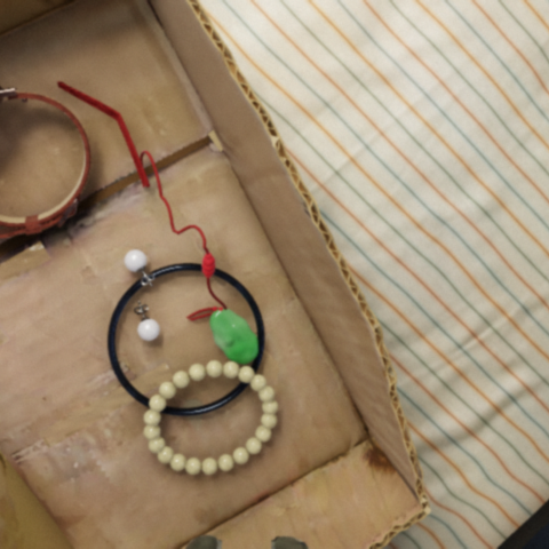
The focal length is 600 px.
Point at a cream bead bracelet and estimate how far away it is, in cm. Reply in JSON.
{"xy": [193, 468], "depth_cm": 27.0}
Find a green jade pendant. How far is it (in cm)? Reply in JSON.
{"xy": [236, 341], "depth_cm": 26.7}
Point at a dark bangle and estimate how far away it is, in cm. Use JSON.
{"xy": [112, 339], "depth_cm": 25.8}
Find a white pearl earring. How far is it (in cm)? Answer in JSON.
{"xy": [150, 331], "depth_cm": 25.6}
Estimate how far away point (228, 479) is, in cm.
28.2
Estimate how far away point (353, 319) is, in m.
0.233
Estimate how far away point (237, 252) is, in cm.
26.8
